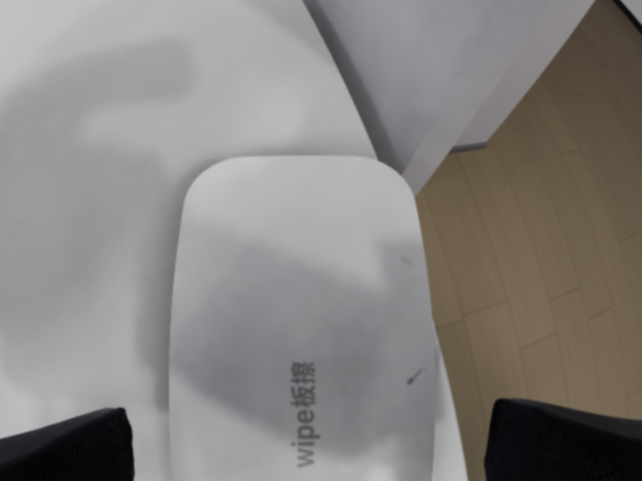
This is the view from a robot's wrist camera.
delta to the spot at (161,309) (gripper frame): 47 mm left / 29 mm up / 31 mm forward
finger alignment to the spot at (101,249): 72 mm left / 48 mm up
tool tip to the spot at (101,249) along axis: 37 mm
